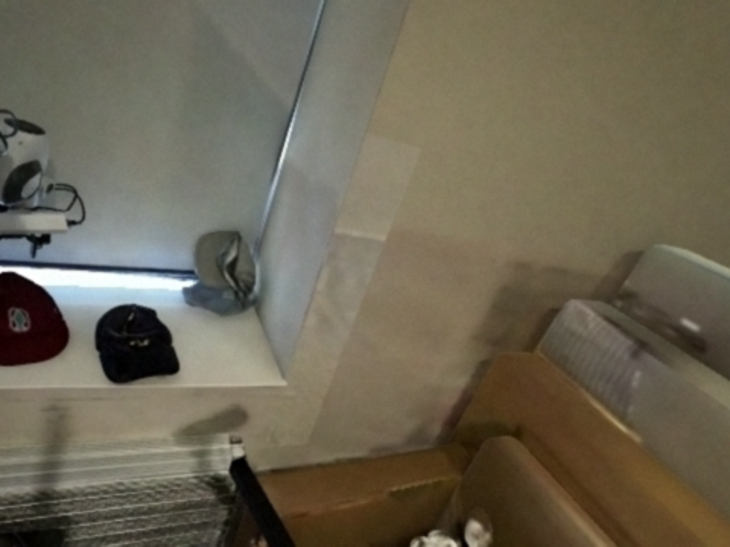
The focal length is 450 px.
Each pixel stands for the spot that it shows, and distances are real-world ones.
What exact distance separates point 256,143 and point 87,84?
429 mm

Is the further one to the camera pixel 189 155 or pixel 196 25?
pixel 189 155

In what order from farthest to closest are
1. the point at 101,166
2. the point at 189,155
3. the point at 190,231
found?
the point at 190,231
the point at 189,155
the point at 101,166

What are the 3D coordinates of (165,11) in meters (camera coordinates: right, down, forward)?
(-0.468, -0.606, 1.002)

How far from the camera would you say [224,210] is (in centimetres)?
131.8

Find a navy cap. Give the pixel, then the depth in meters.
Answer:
(140, 336), 1.034 meters

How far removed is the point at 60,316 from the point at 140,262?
282mm

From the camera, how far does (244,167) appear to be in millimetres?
1281

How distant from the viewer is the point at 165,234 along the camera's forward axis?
126.2 centimetres

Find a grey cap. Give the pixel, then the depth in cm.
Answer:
[228, 248], 136.7 cm

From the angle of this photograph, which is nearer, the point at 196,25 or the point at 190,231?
the point at 196,25

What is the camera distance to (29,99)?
0.948m

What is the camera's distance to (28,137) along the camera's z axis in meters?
0.817

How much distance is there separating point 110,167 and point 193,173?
0.685 ft

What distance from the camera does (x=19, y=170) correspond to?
787 millimetres

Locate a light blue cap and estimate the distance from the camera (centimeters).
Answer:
(210, 303), 126.7 centimeters

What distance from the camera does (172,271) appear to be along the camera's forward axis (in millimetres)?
1323

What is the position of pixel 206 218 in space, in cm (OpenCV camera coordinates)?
(-48.2, -16.6, 130.2)

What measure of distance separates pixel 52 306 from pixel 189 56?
68.9 centimetres

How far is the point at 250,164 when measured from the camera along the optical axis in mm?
1285
